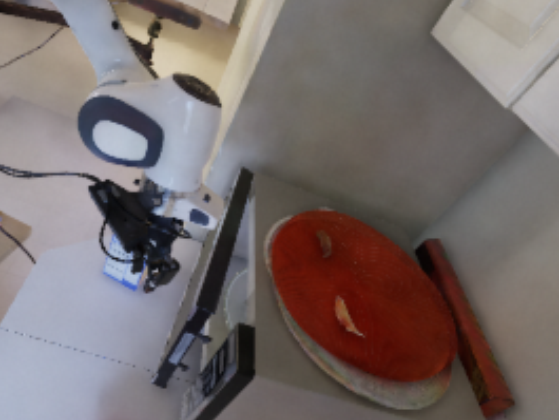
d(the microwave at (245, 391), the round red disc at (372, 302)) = 13 in
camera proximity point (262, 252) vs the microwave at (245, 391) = the microwave at (245, 391)
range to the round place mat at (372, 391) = 24 in
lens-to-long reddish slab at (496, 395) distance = 29 in
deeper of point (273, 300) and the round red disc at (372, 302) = the round red disc at (372, 302)
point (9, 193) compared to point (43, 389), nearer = point (43, 389)
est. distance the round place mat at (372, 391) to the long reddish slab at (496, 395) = 10 in
